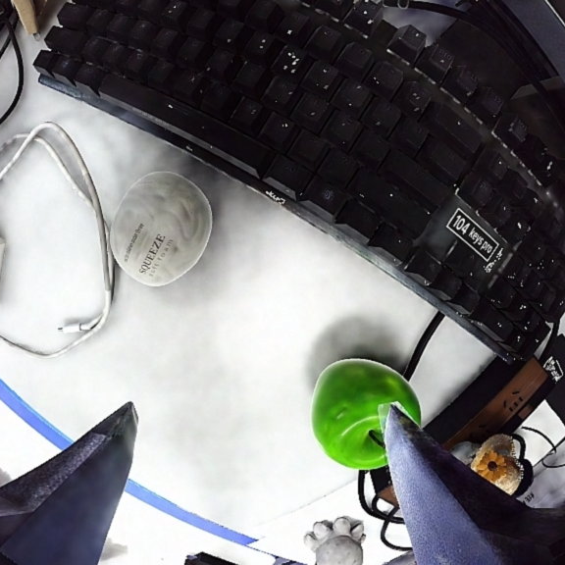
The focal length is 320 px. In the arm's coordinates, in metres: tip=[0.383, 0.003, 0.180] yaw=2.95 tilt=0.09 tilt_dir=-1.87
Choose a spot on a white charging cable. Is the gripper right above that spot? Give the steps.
White charging cable: pixel (94, 197)
Spot straight below the gripper: (268, 294)
Error right in the image ≈ -0.100 m
Error up in the image ≈ 0.074 m
Image right, in the arm's axes = (cos(yaw), sin(yaw)) = (cos(2.95), sin(2.95)) = (-0.982, 0.190)
Image up, in the arm's axes = (-sin(yaw), cos(yaw)) = (-0.190, -0.982)
Move = error right × image right + error up × image up = -0.100 × (-0.982, 0.190) + 0.074 × (-0.190, -0.982) = (0.084, -0.092) m
Target = tip + move = (0.383, 0.003) + (0.084, -0.092) = (0.467, -0.089) m
Length of the move = √(0.084² + (-0.092)²) = 0.125 m
Lined up (within 0.02 m)? 0.125 ≥ 0.02, so no
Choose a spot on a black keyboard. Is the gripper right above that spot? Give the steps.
Black keyboard: pixel (422, 218)
Spot straight below the gripper: (268, 294)
Error right in the image ≈ 0.087 m
Error up in the image ≈ 0.060 m
Image right, in the arm's axes = (cos(yaw), sin(yaw)) = (cos(2.95), sin(2.95)) = (-0.982, 0.190)
Image up, in the arm's axes = (-sin(yaw), cos(yaw)) = (-0.190, -0.982)
Move = error right × image right + error up × image up = 0.087 × (-0.982, 0.190) + 0.060 × (-0.190, -0.982) = (-0.097, -0.042) m
Target = tip + move = (0.383, 0.003) + (-0.097, -0.042) = (0.286, -0.039) m
Length of the move = √((-0.097)² + (-0.042)²) = 0.106 m
Lined up (within 0.02 m)? 0.106 ≥ 0.02, so no
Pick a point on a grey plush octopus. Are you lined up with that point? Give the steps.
Grey plush octopus: pixel (329, 550)
Spot straight below the gripper: (268, 294)
Error right in the image ≈ 0.067 m
Error up in the image ≈ -0.304 m
Image right, in the arm's axes = (cos(yaw), sin(yaw)) = (cos(2.95), sin(2.95)) = (-0.982, 0.190)
Image up, in the arm's axes = (-sin(yaw), cos(yaw)) = (-0.190, -0.982)
Move = error right × image right + error up × image up = 0.067 × (-0.982, 0.190) + (-0.304) × (-0.190, -0.982) = (-0.008, 0.311) m
Target = tip + move = (0.383, 0.003) + (-0.008, 0.311) = (0.375, 0.314) m
Length of the move = √((-0.008)² + 0.311²) = 0.311 m
Lined up (within 0.02 m)? 0.311 ≥ 0.02, so no
